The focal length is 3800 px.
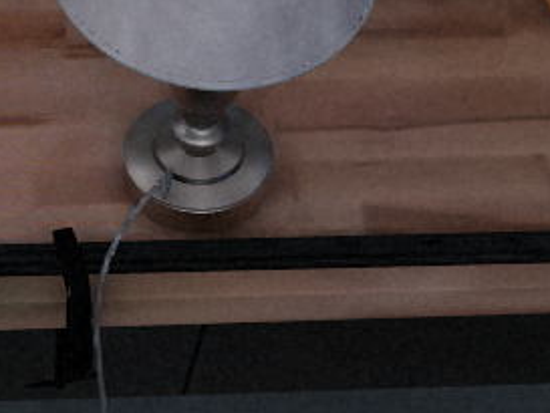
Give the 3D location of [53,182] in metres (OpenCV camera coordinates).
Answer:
(-0.186, -0.020, 3.194)

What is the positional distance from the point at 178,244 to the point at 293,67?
0.273m

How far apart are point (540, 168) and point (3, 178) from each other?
457mm

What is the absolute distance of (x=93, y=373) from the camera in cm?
326.7

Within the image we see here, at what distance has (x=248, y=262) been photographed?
10.328ft

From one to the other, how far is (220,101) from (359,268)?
0.629ft

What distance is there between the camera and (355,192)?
126.37 inches

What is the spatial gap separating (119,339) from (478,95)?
94.8cm

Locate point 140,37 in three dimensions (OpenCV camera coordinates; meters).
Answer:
(-0.103, -0.129, 2.895)

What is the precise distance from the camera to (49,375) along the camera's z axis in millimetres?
4099

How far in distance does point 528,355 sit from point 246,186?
1058 millimetres

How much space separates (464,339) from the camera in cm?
416.8

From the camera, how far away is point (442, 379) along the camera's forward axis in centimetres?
413.2

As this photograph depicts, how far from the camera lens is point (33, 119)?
10.612 feet

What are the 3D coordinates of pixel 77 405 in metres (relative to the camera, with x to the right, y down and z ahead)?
(-0.176, 0.178, 3.383)

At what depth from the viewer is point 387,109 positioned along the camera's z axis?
3.269m

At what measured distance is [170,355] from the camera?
4.127 metres

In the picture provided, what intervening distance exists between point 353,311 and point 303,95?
0.215 meters
